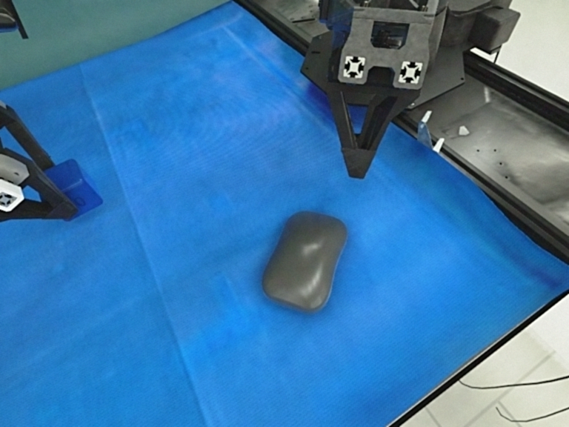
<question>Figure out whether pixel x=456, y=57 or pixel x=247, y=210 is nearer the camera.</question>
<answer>Pixel x=247, y=210</answer>
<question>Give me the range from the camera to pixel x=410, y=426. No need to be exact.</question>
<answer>33 inches</answer>
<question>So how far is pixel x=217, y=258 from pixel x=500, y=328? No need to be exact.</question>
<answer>10 inches</answer>
